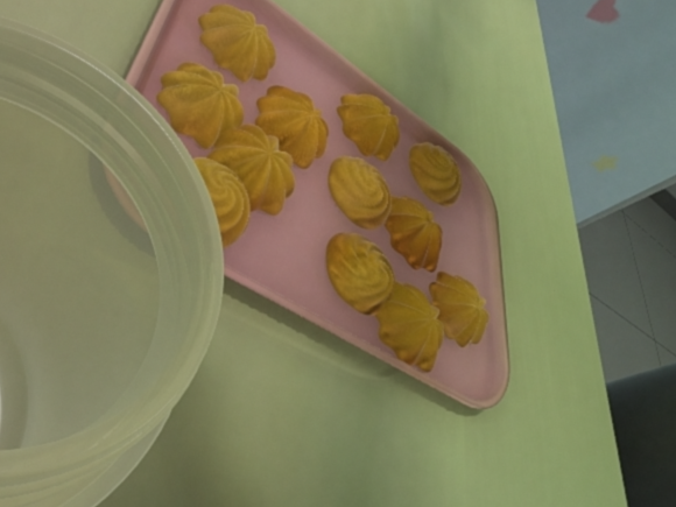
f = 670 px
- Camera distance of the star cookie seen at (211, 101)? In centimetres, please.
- 28.3 cm
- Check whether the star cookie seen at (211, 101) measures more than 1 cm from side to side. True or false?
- true
